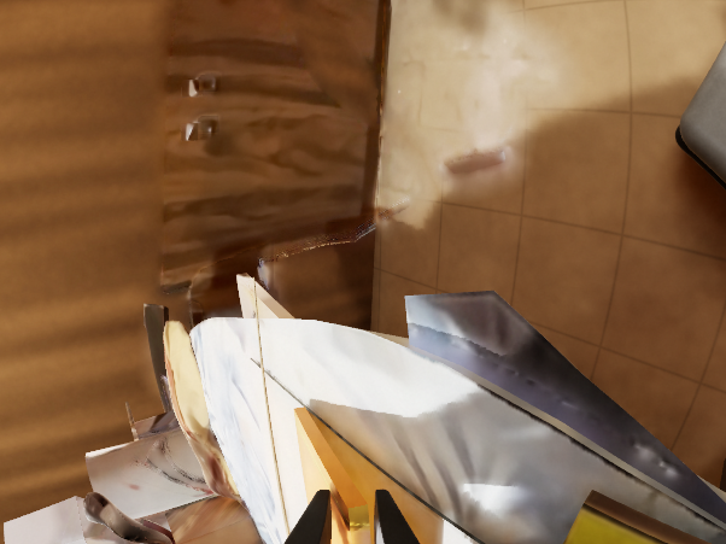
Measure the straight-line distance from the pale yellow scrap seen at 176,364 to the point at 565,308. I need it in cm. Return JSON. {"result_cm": 78.9}
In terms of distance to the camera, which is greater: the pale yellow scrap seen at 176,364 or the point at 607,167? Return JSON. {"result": "point at 607,167"}
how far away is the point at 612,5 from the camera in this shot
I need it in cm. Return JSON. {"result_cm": 55.9}
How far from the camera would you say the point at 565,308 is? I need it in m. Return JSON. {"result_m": 0.806}
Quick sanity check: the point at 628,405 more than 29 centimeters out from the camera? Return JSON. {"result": true}
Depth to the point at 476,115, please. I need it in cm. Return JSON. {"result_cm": 90.0}
